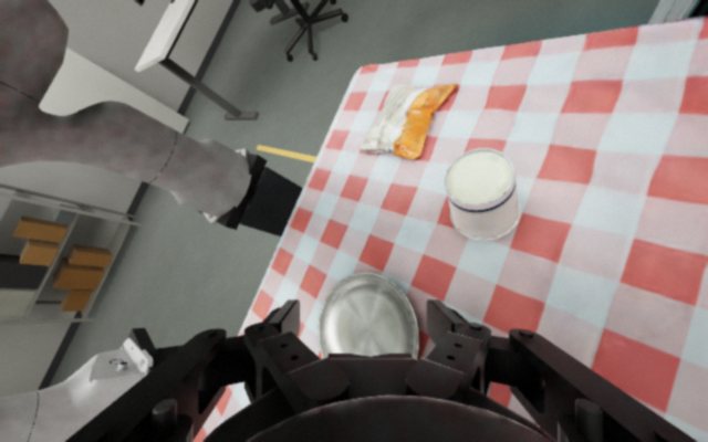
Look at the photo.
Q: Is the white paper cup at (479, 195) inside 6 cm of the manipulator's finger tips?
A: no
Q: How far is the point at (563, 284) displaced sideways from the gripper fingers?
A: right 7.3 in
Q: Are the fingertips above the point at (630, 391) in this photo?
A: yes
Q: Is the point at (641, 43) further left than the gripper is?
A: no
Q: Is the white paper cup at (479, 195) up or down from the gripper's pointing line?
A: up
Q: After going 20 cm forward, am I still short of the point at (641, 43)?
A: no
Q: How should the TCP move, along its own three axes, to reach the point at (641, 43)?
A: right 11.2 in, up 9.5 in and forward 3.3 in
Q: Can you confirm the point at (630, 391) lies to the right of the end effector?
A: yes
